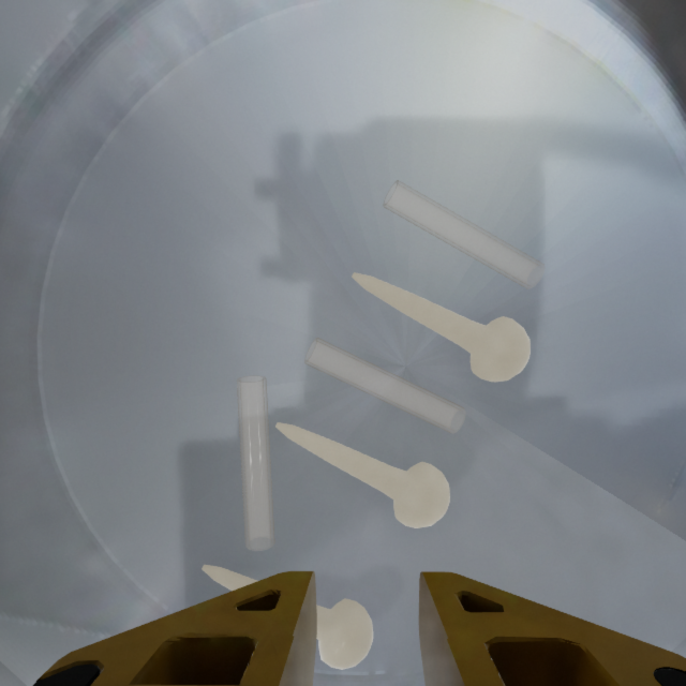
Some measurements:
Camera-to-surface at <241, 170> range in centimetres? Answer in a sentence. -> The z-distance from the camera to the surface at <241, 170> is 12.5 cm.
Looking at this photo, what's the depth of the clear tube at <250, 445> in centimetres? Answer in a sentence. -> Looking through the camera, the clear tube at <250, 445> is about 12.9 cm away.
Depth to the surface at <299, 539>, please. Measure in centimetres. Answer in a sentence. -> The estimated depth of the surface at <299, 539> from the camera is 14.3 cm.
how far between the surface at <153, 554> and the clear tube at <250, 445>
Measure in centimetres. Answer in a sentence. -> The vector from the surface at <153, 554> to the clear tube at <250, 445> has a length of 3.8 cm.
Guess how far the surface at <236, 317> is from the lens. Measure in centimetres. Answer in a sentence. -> Looking through the camera, the surface at <236, 317> is about 13.1 cm away.
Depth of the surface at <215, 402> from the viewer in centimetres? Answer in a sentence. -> From the viewpoint of this photo, the surface at <215, 402> is 13.3 cm away.
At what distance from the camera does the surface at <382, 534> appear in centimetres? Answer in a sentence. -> The distance from the camera to the surface at <382, 534> is 14.7 cm.
